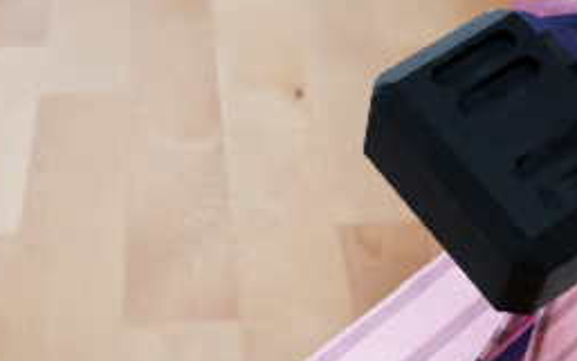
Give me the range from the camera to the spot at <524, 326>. 499 millimetres.
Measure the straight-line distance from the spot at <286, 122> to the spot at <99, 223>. 121 millimetres.
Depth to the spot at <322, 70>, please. 795 millimetres.
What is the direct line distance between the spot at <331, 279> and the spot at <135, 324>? 79 millimetres.
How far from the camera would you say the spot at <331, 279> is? 616 millimetres.
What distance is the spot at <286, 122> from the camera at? 743 millimetres.
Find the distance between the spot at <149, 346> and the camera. 577 millimetres.
